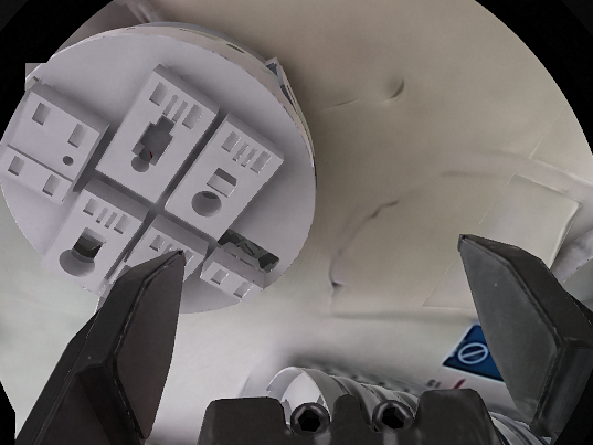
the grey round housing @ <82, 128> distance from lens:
4.9in
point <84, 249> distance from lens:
6.7in
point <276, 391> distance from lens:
10.2in
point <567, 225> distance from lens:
7.9in
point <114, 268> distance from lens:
6.3in
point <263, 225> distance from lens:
6.0in
